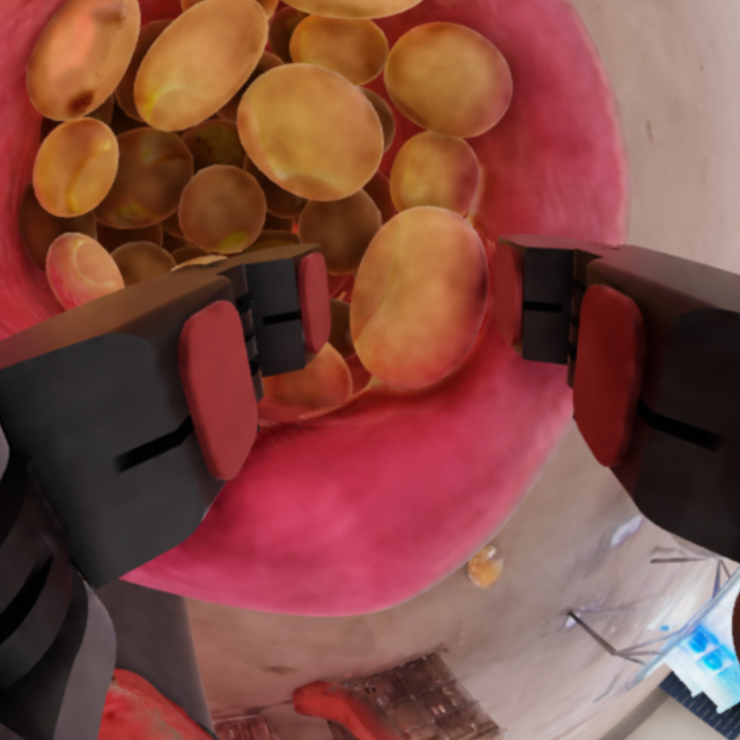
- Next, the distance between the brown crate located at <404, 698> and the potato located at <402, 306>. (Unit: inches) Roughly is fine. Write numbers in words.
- Thirty-nine inches.
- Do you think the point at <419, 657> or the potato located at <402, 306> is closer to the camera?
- The potato located at <402, 306>.
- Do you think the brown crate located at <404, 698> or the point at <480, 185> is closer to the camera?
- The point at <480, 185>.
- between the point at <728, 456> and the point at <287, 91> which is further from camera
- The point at <287, 91>.
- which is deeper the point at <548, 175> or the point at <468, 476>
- The point at <548, 175>.
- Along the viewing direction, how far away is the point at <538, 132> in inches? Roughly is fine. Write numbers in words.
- Six inches.
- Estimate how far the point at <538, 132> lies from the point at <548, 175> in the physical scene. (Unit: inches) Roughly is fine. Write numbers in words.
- One inch.
